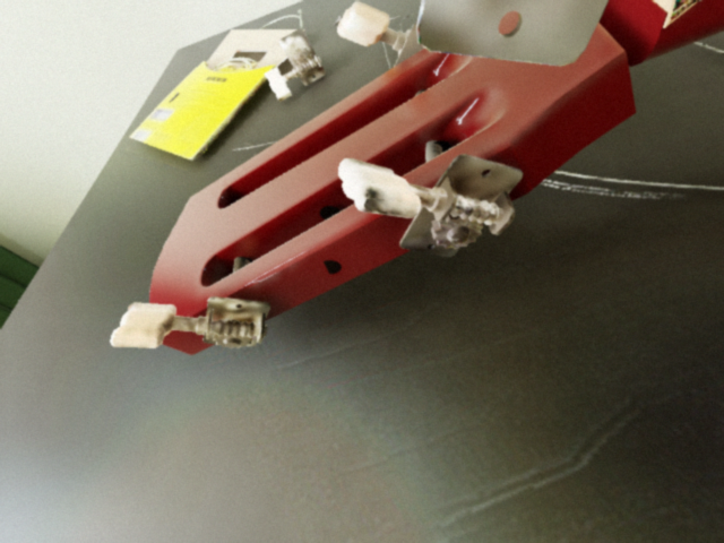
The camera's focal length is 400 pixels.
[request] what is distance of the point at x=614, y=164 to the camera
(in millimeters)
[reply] 175
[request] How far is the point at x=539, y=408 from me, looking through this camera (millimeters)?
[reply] 132
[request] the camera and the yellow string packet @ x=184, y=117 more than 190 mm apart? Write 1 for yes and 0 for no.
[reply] 1
